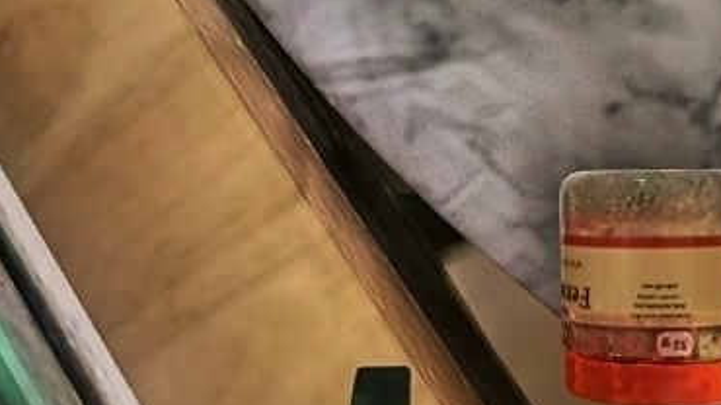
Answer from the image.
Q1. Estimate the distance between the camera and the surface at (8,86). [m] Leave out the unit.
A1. 0.33

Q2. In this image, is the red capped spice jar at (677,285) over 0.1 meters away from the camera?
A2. yes

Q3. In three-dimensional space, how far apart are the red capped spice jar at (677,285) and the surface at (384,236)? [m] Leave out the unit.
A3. 0.10

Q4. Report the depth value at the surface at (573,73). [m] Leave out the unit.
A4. 0.33

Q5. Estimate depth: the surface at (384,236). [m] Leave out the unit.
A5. 0.36

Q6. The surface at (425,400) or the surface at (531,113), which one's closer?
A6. surface at (425,400)

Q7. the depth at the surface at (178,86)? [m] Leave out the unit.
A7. 0.31

